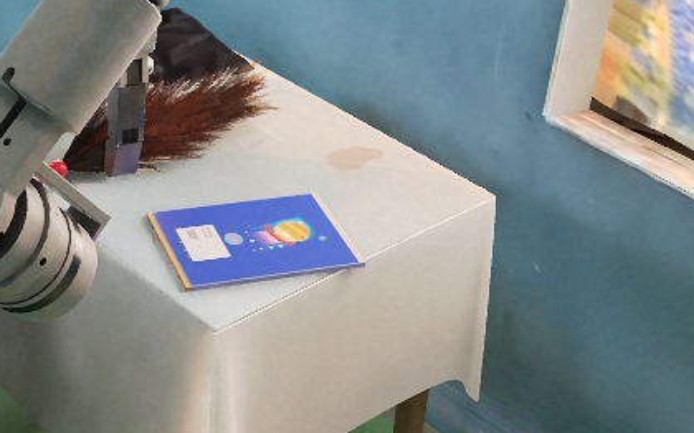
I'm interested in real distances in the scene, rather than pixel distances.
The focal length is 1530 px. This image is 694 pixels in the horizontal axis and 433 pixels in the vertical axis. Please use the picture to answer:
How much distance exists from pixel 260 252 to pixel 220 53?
52.5 cm

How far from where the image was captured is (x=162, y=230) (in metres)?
1.855

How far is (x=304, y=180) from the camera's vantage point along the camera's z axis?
6.581 feet

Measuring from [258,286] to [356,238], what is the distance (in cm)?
16.8

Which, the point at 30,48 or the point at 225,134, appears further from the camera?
the point at 225,134

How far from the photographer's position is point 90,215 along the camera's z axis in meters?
1.423

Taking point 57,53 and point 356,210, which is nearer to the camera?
point 57,53

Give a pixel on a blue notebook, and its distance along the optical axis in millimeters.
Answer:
[251, 230], 1877 millimeters

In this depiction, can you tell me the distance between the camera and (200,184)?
197.0cm

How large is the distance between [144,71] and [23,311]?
0.453 meters

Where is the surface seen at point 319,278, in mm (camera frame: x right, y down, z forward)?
(-32, 73, 1820)

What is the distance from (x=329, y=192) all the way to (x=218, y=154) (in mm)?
165

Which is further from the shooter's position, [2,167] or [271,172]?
[271,172]

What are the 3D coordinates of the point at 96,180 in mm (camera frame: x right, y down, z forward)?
(-318, -45, 1949)

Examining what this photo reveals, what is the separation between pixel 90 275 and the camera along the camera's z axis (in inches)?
55.85

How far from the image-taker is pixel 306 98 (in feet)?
7.223

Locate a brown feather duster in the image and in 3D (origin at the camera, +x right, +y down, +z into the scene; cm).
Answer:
(169, 141), at (-22.7, -9.6, 196.1)

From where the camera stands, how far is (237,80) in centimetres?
209.6

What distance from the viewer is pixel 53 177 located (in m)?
1.358
